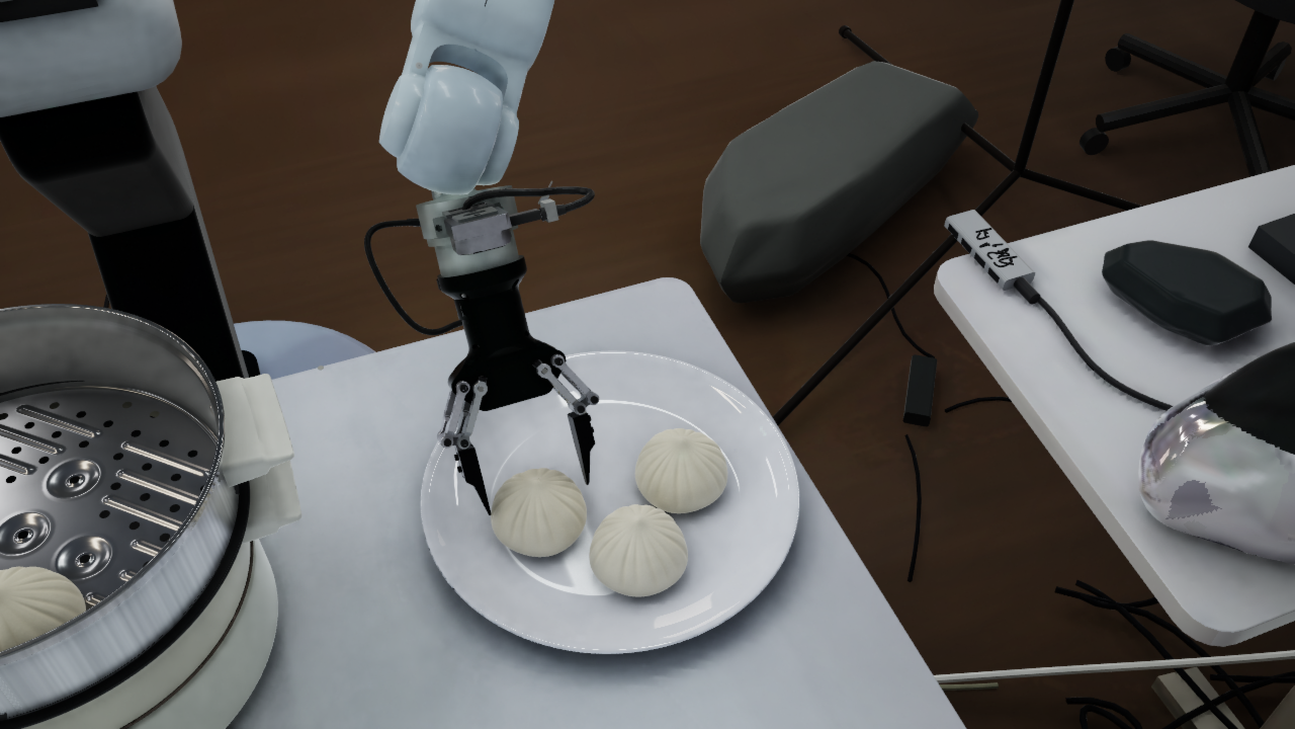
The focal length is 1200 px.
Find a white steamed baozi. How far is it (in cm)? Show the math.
Position in the image: (682, 460)
Opposite edges: (635, 470), (727, 470)
Size in pixels = 727 - 635 = 92 px
True size ≈ 7.7 cm
Depth = focal length * true size / size in pixels = 1200 * 7.7 / 92 = 100.4 cm
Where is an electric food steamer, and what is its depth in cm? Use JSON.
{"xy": [265, 492], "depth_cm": 83.9}
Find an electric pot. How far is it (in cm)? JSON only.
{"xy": [252, 645], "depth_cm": 86.2}
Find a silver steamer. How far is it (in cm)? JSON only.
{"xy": [33, 339], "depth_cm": 87.0}
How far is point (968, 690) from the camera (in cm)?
173.1
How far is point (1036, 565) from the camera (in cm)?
188.2
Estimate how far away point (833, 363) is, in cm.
209.1
